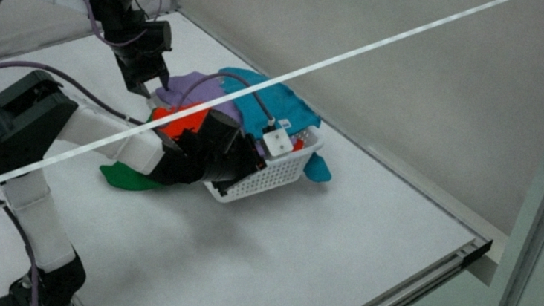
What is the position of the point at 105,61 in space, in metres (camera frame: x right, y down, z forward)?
(-0.425, -0.235, 1.769)

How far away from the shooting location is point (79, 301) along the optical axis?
1.167 meters

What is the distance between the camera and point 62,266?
1011 mm

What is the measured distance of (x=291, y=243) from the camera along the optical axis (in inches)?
51.07

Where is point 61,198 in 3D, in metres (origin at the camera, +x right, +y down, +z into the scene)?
(-0.414, 0.090, 1.354)

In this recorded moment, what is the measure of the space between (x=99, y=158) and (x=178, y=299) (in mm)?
424

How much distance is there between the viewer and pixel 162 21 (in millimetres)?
1264

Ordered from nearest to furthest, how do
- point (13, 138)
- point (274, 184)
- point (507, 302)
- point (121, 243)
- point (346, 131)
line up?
point (13, 138) < point (121, 243) < point (274, 184) < point (507, 302) < point (346, 131)

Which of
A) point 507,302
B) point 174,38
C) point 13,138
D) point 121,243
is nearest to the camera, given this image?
point 13,138

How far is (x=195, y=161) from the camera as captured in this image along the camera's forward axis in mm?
1057

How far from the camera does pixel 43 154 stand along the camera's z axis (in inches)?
34.19

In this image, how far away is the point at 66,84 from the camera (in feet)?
5.493

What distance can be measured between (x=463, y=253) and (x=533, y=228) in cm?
13.9

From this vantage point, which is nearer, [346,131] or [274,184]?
[274,184]

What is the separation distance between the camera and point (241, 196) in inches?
52.88

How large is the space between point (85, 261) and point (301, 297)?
38.8 cm

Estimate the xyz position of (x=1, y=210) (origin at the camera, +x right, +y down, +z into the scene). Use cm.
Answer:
(-51.6, 11.0, 131.1)

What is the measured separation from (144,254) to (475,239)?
629mm

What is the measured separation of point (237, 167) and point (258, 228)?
211 millimetres

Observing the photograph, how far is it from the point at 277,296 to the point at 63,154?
2.282 ft

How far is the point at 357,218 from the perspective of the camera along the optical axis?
4.474ft

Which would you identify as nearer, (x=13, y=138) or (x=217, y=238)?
(x=13, y=138)

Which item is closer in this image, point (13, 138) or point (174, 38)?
point (13, 138)
